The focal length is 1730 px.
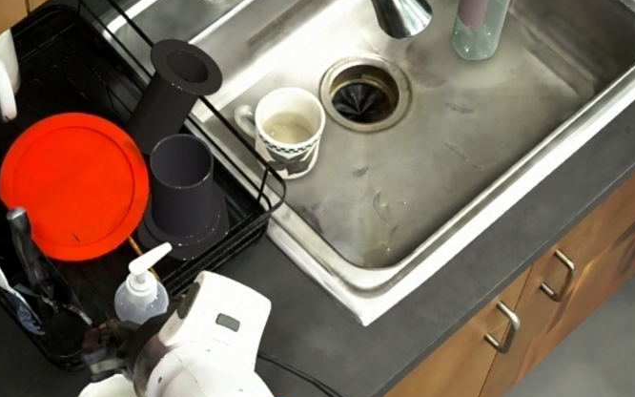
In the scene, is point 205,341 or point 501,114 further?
point 501,114

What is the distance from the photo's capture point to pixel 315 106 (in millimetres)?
2034

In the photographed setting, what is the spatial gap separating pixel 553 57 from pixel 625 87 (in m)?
0.183

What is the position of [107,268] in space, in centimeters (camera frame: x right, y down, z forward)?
(-22.5, 7.5, 184.5)

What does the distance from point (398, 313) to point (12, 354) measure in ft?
1.354

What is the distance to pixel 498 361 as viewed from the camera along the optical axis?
93.83 inches

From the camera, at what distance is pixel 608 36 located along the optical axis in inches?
84.36

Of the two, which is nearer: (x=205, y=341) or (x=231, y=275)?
(x=205, y=341)

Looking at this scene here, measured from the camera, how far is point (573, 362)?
2.796 metres

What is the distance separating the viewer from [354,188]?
6.816ft

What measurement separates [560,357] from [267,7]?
970mm

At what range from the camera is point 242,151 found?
208.7 centimetres

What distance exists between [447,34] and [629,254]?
1.844ft

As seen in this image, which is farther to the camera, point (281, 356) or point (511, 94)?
point (511, 94)

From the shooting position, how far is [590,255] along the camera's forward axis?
7.663 ft

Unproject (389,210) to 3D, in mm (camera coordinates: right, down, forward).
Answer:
(86, 14, 2064)

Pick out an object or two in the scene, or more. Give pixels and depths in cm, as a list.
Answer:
- black dish rack [187, 272]: 173.1 cm
- red-orange disc [91, 195]: 182.0 cm
- dark grey hollow cylinder [191, 228]: 179.8 cm
- white cup [283, 136]: 209.0 cm

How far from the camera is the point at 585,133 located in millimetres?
1982
